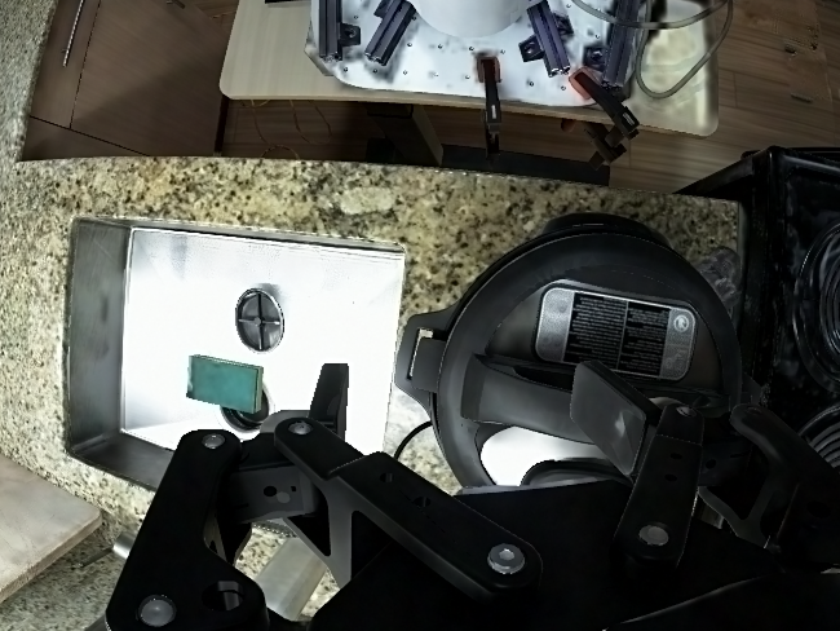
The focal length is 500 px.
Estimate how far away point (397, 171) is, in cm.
56.0
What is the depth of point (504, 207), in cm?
53.3
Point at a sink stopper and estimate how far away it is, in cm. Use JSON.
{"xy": [256, 305], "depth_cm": 75.3}
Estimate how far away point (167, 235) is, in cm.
80.1
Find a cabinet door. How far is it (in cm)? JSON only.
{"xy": [135, 93], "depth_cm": 104.6}
